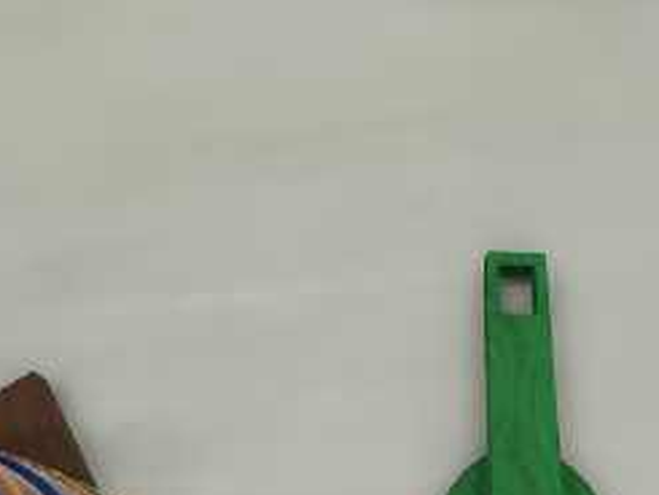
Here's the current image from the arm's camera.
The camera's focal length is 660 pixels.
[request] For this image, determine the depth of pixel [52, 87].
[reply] 44.0 cm
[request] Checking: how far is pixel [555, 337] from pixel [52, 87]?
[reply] 33.8 cm
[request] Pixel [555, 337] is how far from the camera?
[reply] 31.7 cm
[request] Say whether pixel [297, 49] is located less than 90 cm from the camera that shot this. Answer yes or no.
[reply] yes
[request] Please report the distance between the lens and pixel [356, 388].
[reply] 32.1 cm
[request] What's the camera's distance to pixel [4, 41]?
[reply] 46.5 cm
